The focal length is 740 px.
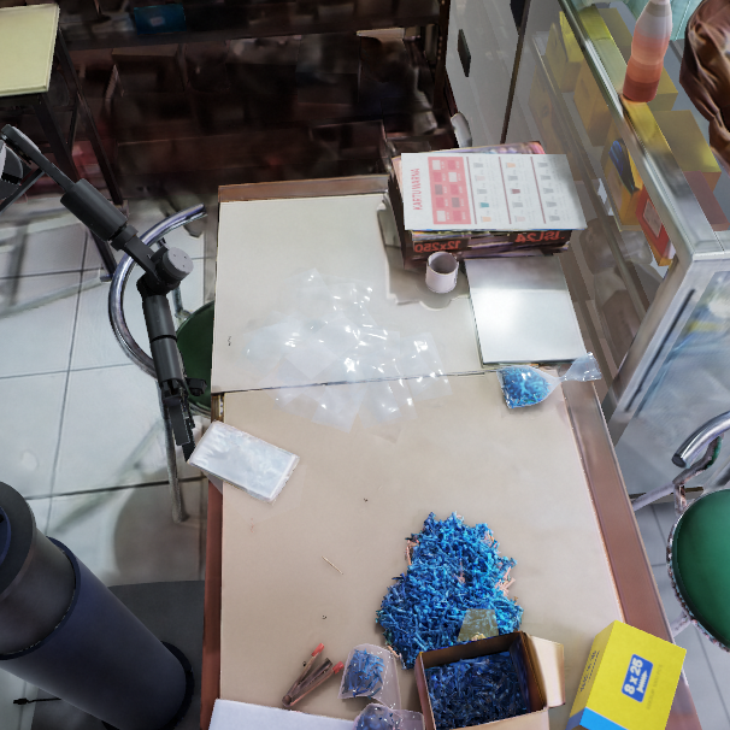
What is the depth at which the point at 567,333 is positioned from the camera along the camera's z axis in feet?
4.50

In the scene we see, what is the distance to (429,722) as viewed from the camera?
38.03 inches

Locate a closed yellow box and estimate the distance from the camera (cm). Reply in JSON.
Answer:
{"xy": [606, 718], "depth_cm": 93.5}

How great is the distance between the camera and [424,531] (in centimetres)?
116.5

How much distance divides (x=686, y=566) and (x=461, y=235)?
30.18 inches

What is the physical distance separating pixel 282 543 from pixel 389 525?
0.17 m

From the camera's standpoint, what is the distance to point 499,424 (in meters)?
1.27

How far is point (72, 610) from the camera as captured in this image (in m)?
1.09

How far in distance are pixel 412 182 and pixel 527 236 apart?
0.823 ft

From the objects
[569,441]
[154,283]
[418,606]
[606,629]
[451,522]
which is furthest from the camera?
[154,283]

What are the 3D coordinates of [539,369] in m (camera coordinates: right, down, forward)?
(0.316, 0.007, 1.335)

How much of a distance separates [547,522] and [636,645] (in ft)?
0.79

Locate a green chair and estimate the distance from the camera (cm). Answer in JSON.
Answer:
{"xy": [119, 323], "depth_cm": 147.1}

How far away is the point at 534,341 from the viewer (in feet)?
4.47

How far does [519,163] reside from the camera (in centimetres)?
148.4

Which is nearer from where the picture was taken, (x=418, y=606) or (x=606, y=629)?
(x=606, y=629)

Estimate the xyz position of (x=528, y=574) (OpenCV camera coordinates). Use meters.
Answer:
(0.249, 0.318, 1.133)

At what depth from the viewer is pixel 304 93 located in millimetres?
2666

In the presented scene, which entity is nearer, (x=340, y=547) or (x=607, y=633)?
(x=607, y=633)
